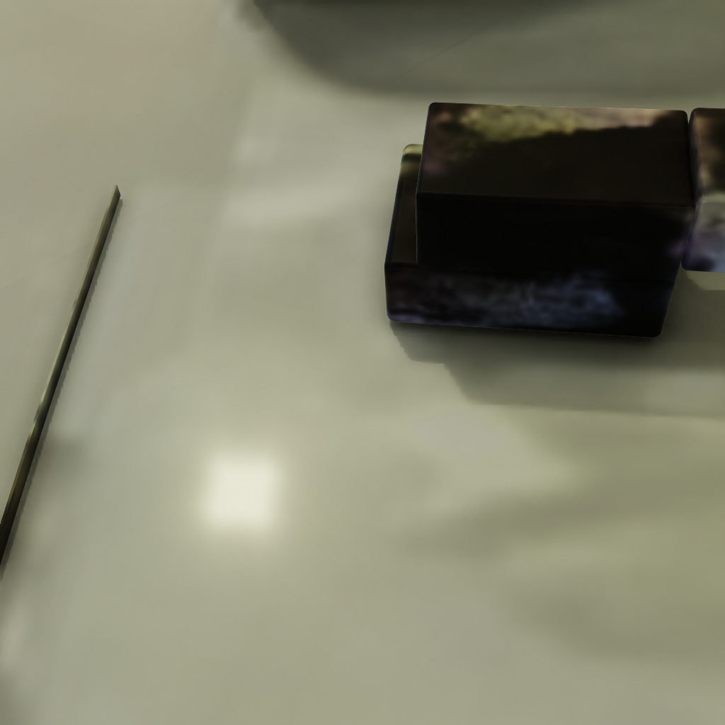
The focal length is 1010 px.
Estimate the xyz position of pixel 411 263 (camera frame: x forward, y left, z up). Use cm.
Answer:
(29.2, -1.4, 2.9)

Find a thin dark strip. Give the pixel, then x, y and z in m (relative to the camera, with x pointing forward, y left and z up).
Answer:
[102,233], at (0.338, 0.087, 0.043)

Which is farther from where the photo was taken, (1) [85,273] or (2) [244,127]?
(2) [244,127]

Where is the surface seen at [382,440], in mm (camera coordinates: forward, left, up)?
(288, -6, -22)

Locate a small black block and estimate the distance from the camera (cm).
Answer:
(644, 179), 26.9 cm

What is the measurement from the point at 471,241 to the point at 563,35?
0.526 ft

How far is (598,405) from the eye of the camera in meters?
0.292

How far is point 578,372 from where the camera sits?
0.299 meters

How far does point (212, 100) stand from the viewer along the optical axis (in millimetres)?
386

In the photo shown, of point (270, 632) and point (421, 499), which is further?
point (421, 499)

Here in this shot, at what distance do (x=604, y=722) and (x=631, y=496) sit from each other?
62 millimetres

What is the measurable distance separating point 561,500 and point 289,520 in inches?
2.91

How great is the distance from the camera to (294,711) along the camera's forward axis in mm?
242

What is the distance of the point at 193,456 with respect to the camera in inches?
11.35

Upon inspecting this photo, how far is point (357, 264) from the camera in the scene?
33.0 cm

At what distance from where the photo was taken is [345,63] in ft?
1.301

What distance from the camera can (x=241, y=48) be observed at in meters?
0.406

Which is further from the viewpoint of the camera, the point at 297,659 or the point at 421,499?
the point at 421,499
